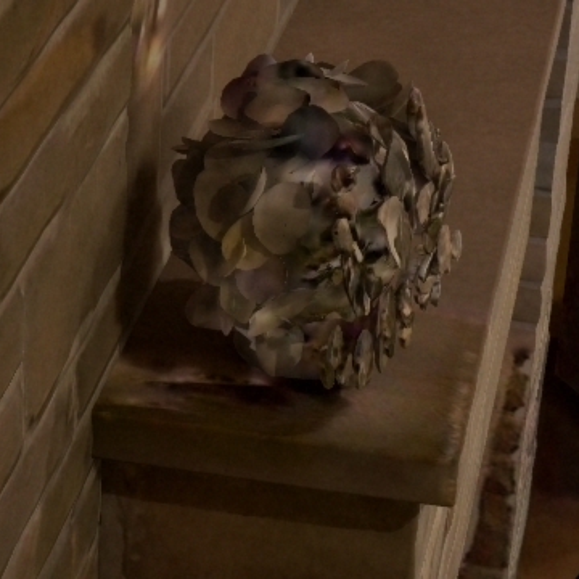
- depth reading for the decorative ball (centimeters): 169
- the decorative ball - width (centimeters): 19
